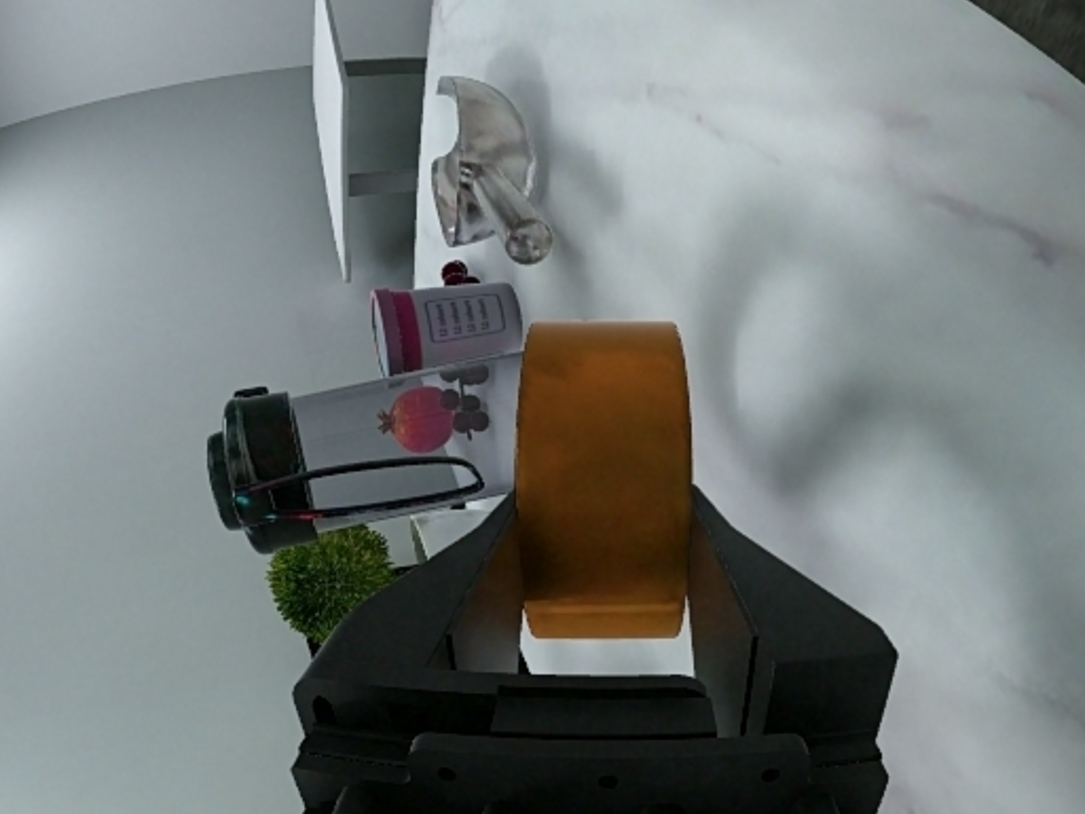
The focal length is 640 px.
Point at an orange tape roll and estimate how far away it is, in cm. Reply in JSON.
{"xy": [572, 514], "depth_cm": 14.6}
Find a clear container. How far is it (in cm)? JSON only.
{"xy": [426, 430], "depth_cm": 29.4}
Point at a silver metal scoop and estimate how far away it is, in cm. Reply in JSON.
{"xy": [489, 153], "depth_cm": 32.4}
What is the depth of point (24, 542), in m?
1.115
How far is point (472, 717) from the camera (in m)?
0.083
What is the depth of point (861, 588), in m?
0.200
